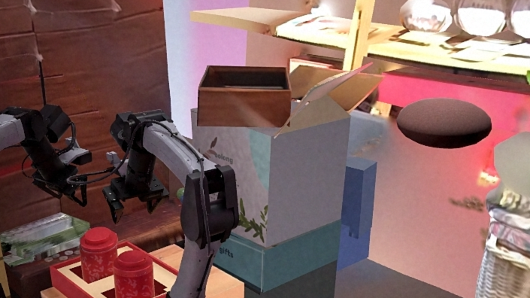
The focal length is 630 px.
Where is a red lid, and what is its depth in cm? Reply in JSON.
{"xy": [107, 240], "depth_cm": 159.5}
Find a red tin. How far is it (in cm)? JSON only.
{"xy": [131, 289], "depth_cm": 147.6}
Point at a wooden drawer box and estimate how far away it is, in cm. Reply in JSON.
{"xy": [218, 98], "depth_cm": 164.8}
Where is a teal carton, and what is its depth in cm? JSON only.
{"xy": [249, 259], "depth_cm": 182.4}
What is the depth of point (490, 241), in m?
1.891
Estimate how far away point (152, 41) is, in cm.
189.5
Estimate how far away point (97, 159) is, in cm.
191.1
